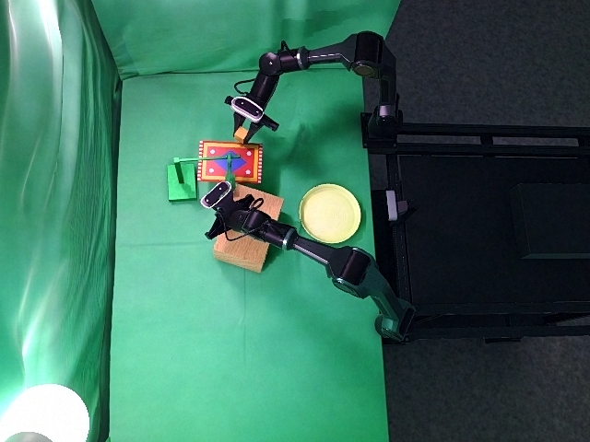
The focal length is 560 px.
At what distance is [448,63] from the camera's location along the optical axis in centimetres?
277.0

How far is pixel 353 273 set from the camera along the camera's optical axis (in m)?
1.26

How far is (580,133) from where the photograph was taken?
1.90 m

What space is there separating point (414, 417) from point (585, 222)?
103.5 centimetres

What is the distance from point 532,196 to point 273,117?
2.805ft

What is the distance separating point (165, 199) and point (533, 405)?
1.75 metres

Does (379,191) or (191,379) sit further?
(379,191)

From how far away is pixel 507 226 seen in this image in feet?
5.88

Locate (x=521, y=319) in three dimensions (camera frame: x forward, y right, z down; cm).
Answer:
(216.4, 88.1, 38.6)

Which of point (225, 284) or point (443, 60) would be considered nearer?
point (225, 284)

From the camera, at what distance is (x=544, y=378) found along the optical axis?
2.36 metres

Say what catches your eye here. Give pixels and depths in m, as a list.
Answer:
- green stand (181, 191): 1.616 m
- cream yellow plate (342, 213): 1.672 m

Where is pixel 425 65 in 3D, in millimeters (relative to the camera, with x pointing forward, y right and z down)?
(2750, 646, -769)

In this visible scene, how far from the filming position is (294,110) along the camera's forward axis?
175.7cm

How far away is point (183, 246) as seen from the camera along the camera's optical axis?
1.59m

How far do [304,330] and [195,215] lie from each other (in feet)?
1.50

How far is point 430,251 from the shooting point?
1737 mm
